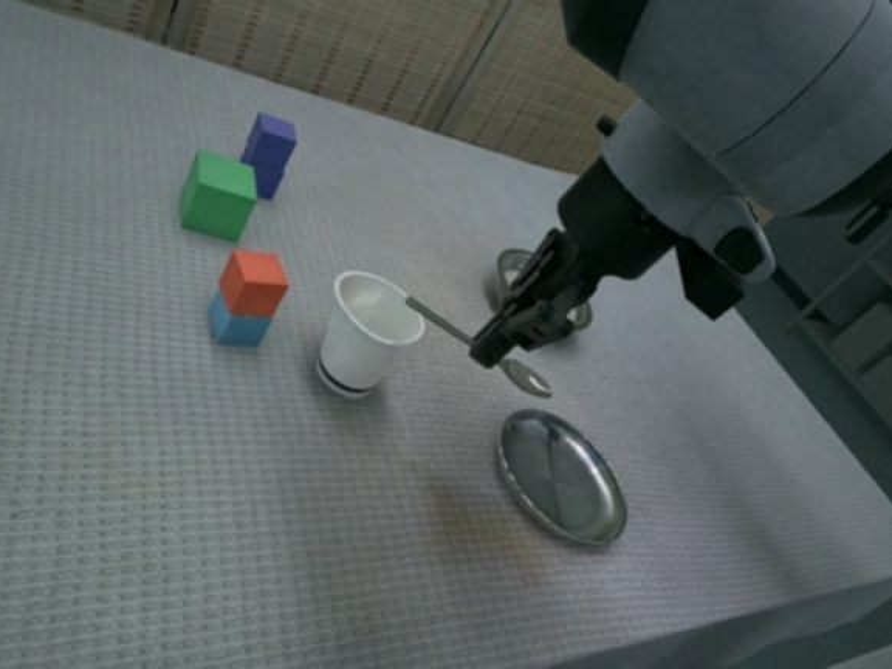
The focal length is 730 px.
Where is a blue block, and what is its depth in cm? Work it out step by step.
Position in the image: (243, 325)
Edge pixels: (208, 309), (261, 340)
Apparent size = √((261 − 208)² + (340 − 309)²) = 61 px
Real size ≈ 4.8 cm
Distance = focal length × real size / apparent size = 730 × 4.8 / 61 = 57.4 cm
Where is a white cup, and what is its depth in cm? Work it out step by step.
Position in the image: (377, 341)
Edge pixels: (359, 396), (384, 280)
Apparent size = √((384 − 359)² + (396 − 280)²) = 119 px
Real size ≈ 9.8 cm
Distance = focal length × real size / apparent size = 730 × 9.8 / 119 = 60.1 cm
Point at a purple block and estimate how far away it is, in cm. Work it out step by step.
Position in the image: (279, 135)
Edge pixels: (249, 133), (294, 149)
Apparent size = √((294 − 249)² + (149 − 133)²) = 48 px
Real size ≈ 4.9 cm
Distance = focal length × real size / apparent size = 730 × 4.9 / 48 = 74.5 cm
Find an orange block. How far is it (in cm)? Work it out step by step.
Position in the image: (240, 276)
Edge pixels: (220, 280), (288, 288)
Apparent size = √((288 − 220)² + (288 − 280)²) = 68 px
Real size ≈ 5.3 cm
Distance = focal length × real size / apparent size = 730 × 5.3 / 68 = 56.9 cm
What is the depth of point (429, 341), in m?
0.720
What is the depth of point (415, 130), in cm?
106.9
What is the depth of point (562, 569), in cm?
59.7
